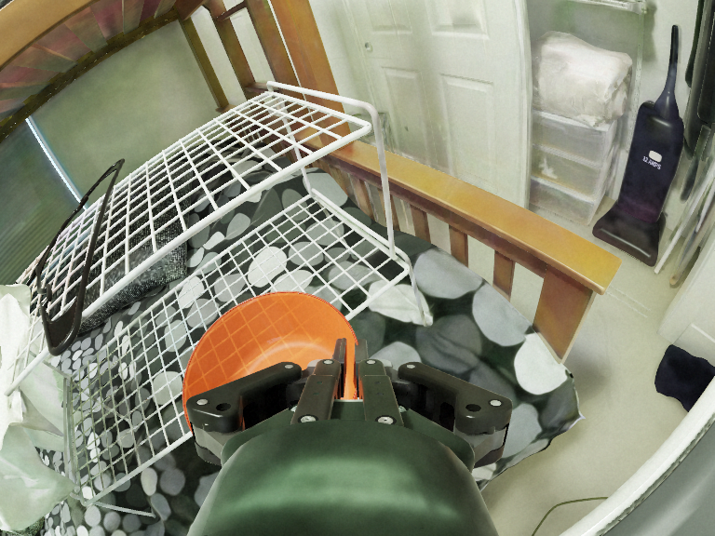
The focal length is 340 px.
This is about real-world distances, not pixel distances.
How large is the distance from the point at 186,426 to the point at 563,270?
2.051 ft

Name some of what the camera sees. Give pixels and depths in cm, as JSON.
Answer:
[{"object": "wire shelf", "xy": [295, 166], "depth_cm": 23.9}, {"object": "vacuum cleaner", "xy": [646, 159], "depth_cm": 112.4}, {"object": "white wire rack", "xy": [348, 218], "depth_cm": 46.0}, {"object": "black hanger", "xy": [67, 328], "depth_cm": 18.3}]

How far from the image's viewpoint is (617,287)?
1.256 metres

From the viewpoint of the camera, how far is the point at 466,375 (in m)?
0.484

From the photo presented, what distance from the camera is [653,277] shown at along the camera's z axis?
121.5 centimetres

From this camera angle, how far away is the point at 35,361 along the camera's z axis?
178 mm

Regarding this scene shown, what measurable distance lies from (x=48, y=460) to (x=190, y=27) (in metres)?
1.574

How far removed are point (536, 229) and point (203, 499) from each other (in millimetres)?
619

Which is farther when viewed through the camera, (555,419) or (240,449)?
(555,419)

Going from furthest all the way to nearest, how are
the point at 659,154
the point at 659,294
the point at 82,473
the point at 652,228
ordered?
the point at 652,228, the point at 659,294, the point at 659,154, the point at 82,473

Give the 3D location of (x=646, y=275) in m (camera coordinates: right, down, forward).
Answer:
(1.384, 0.038, 1.234)

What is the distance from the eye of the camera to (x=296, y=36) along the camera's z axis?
531 millimetres

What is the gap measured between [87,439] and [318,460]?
0.808 meters

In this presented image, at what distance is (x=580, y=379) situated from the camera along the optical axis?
1062 mm

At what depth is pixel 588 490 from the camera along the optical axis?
786 mm

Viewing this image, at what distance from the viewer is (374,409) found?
0.110 metres

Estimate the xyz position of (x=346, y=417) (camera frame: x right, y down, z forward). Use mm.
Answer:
(-4, 54, 116)

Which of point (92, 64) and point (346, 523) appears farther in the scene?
point (92, 64)
